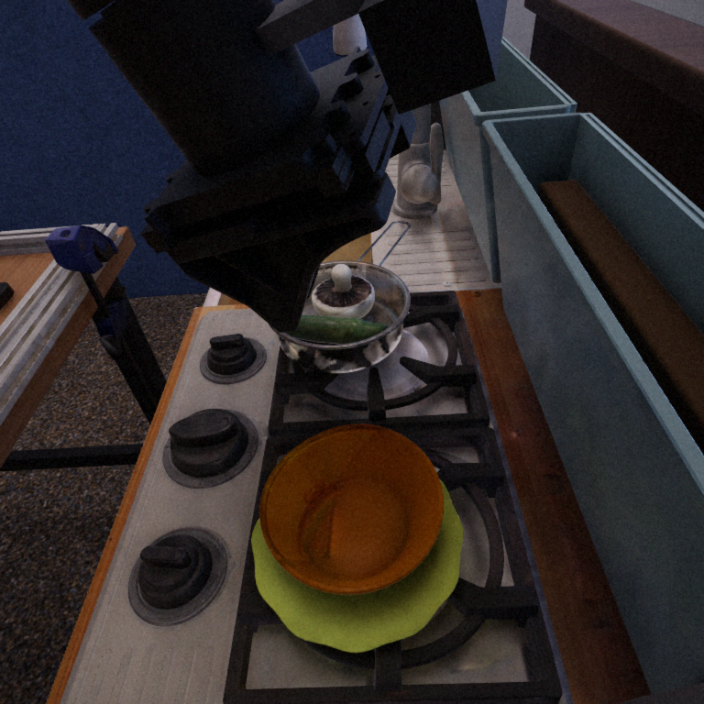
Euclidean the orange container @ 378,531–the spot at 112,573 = 140 mm
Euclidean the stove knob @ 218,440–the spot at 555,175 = 245 mm
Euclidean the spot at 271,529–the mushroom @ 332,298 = 172 mm
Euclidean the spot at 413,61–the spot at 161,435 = 273 mm
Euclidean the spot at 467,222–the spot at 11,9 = 979 mm
